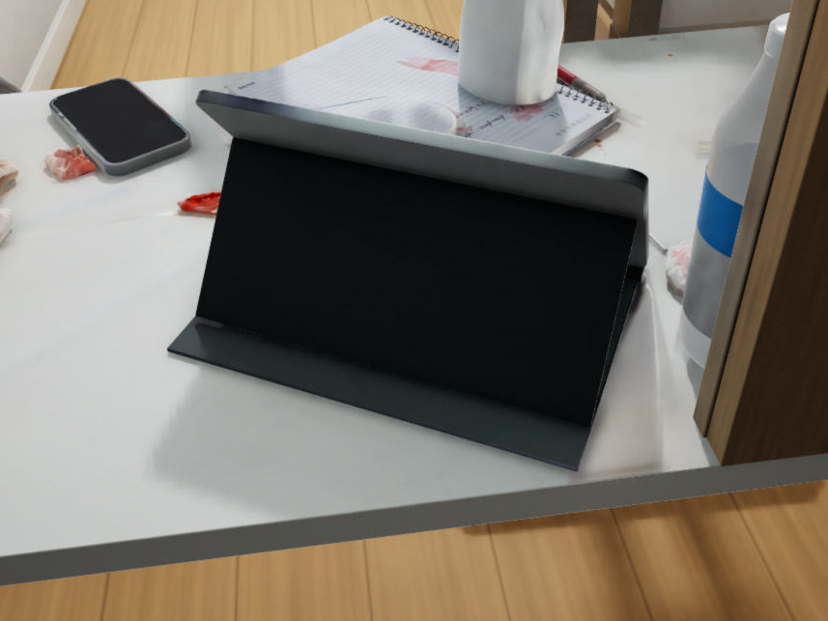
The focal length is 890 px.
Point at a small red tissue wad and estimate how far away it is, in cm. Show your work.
Position in the image: (59, 158)
Edges: (50, 170), (84, 156)
Size in pixels = √((84 − 50)² + (170 − 156)²) = 37 px
Physical size ≈ 2.9 cm
Depth = focal length × physical size ÷ size in pixels = 890 × 2.9 ÷ 37 = 69.8 cm
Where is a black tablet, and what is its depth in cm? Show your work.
Position in the image: (442, 339)
Edges: (209, 246), (623, 323)
Size in pixels = √((623 − 209)² + (323 − 246)²) = 421 px
Physical size ≈ 25.9 cm
Depth = focal length × physical size ÷ size in pixels = 890 × 25.9 ÷ 421 = 54.8 cm
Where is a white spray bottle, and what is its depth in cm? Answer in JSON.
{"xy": [507, 31], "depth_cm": 71.9}
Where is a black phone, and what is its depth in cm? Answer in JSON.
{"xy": [113, 127], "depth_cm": 76.1}
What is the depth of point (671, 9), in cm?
187.3
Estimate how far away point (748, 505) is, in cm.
135.6
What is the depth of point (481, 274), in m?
0.51
